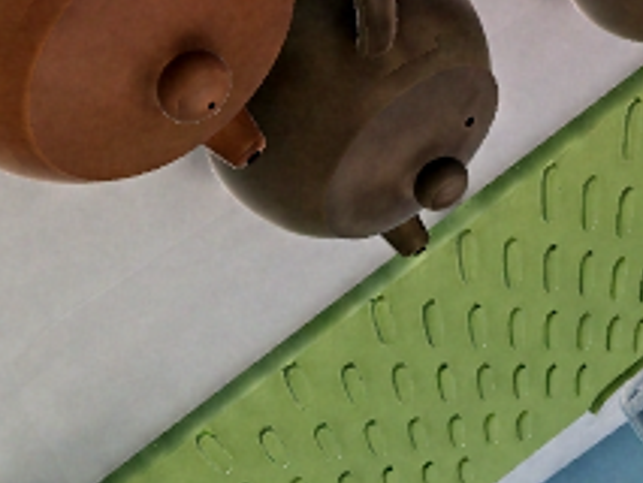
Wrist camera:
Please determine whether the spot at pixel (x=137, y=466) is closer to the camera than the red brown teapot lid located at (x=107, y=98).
No
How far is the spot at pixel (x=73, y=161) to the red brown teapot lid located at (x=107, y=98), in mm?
Roughly 16mm
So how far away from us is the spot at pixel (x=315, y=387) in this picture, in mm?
Roughly 484mm
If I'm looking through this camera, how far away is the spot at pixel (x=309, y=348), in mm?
Roughly 456mm
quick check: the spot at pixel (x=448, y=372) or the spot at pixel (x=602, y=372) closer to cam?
The spot at pixel (x=448, y=372)
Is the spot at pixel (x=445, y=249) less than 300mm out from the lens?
No
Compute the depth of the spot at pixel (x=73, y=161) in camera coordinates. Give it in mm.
Roughly 233mm
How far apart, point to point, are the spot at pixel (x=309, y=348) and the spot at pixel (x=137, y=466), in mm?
Roughly 75mm
